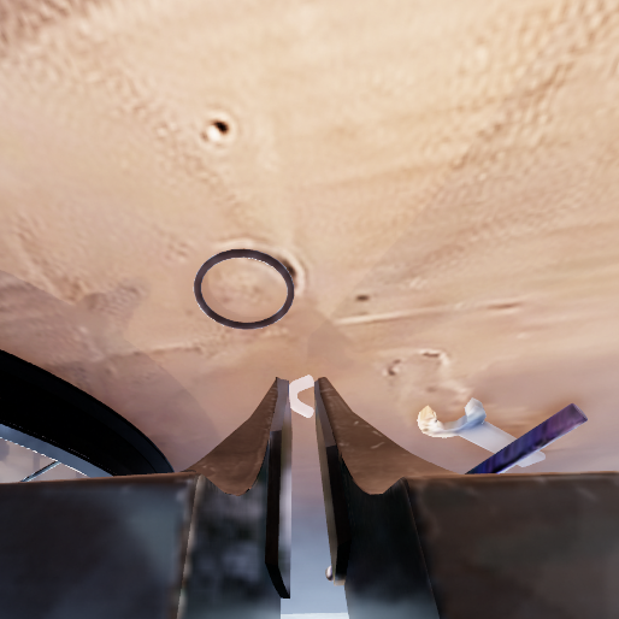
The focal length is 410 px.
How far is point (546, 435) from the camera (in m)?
0.176
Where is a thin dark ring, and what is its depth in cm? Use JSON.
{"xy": [224, 255], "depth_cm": 11.4}
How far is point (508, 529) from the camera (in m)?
0.028
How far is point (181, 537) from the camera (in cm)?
2.9
